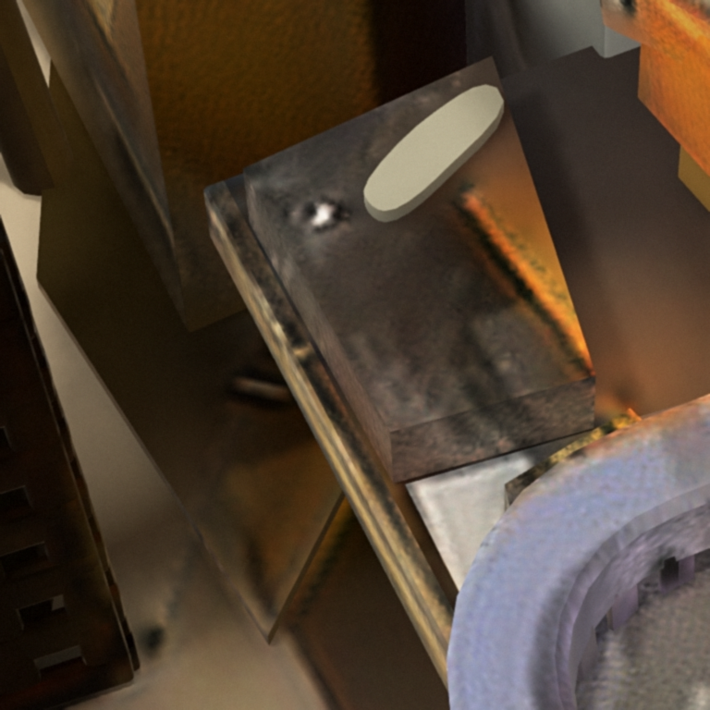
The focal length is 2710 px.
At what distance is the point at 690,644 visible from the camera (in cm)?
42.5

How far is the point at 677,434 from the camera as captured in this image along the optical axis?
0.42 metres

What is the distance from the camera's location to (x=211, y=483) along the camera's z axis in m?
0.74

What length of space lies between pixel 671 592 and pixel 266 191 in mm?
183

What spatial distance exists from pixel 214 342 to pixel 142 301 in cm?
2.6

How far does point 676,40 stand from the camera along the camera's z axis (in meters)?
0.55

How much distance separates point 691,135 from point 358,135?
0.245ft

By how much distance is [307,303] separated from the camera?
57.7 centimetres

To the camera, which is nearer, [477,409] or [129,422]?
[477,409]

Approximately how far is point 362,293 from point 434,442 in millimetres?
37

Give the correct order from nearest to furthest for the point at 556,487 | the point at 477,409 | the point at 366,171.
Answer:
1. the point at 556,487
2. the point at 477,409
3. the point at 366,171

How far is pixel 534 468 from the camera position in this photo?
1.770 feet

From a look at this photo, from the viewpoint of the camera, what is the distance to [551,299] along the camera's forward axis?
0.56m

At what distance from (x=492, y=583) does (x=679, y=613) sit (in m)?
0.04

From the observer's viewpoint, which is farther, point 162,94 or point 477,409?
point 162,94

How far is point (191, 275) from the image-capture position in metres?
0.75

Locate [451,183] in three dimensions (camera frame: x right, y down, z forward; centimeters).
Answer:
(2.1, -3.7, 58.4)

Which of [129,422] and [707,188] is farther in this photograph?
[129,422]

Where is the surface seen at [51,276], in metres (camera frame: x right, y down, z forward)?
(-0.088, -0.023, 0.782)

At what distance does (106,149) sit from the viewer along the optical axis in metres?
0.79

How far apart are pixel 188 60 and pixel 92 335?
11.4cm

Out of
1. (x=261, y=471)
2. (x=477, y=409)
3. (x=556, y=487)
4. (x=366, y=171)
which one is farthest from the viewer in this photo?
(x=261, y=471)

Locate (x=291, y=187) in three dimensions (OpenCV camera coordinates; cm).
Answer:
(-1.4, -3.6, 58.5)
